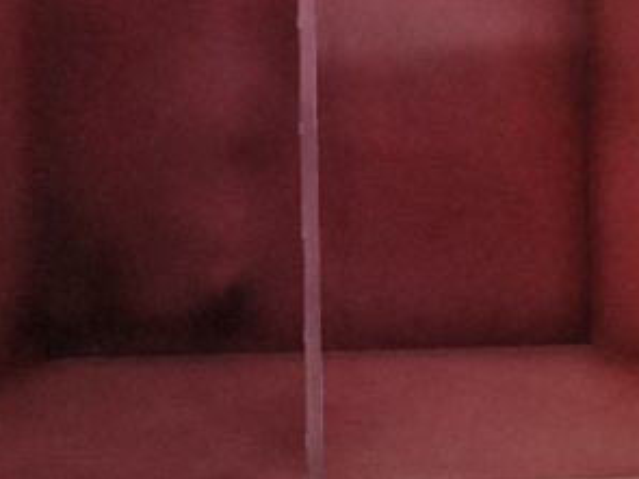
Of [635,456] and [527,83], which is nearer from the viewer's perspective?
[635,456]

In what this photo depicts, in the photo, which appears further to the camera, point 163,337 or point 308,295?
point 163,337

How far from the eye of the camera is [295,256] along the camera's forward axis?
12.4 cm

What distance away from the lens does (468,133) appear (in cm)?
12.4

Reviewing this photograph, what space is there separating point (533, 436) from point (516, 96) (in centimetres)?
7.6

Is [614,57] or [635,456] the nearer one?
[635,456]

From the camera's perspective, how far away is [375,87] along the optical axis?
0.124 metres

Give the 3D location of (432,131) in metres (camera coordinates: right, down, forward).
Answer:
(0.023, -0.022, 0.124)

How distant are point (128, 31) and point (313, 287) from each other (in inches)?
3.45

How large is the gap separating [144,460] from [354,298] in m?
0.065

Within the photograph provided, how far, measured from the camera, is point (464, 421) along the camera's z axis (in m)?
0.077

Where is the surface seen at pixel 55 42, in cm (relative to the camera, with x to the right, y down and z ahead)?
(-5.3, -3.9, 12.2)

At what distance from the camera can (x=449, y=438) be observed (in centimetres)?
7.1

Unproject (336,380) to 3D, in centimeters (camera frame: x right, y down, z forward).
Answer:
(0.3, 2.3, 10.0)

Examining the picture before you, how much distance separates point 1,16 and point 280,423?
0.089m

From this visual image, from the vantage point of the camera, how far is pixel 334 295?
124mm

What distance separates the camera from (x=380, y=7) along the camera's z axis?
124 millimetres

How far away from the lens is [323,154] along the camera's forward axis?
124 millimetres

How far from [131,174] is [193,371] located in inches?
1.67

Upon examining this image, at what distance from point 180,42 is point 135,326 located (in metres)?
0.058

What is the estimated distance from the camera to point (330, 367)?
110 millimetres
